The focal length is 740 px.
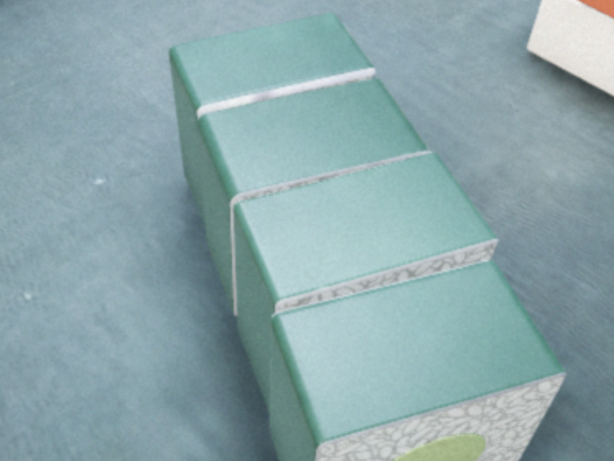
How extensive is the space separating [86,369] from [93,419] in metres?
0.011

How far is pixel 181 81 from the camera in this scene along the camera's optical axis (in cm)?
13.9

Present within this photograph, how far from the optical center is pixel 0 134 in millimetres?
180

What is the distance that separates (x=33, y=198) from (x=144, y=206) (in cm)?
2.6

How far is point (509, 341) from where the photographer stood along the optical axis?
10.3 centimetres

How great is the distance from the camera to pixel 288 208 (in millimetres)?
117

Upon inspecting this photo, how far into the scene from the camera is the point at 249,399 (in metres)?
0.136

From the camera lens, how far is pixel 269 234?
113 mm

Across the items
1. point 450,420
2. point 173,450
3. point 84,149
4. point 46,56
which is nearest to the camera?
point 450,420

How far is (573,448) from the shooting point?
0.132 metres

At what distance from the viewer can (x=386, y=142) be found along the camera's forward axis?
0.129 meters

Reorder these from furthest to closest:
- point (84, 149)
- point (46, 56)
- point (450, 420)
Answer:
point (46, 56) > point (84, 149) > point (450, 420)

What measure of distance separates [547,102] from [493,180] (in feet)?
0.116

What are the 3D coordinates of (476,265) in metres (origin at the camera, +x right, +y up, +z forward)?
(0.025, -0.005, 0.111)

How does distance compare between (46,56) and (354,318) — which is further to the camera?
(46,56)

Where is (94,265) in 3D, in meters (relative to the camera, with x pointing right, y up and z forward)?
(-0.045, -0.008, 0.154)

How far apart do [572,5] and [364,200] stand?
11.0cm

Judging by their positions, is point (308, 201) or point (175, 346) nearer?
point (308, 201)

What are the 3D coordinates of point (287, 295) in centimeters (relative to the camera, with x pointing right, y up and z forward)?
(-0.3, -0.9, 10.6)

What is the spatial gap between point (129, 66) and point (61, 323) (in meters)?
0.084

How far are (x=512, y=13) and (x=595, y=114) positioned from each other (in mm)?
48

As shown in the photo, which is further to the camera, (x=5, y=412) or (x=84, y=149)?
(x=84, y=149)

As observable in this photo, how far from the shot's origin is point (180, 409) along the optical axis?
13.4 centimetres
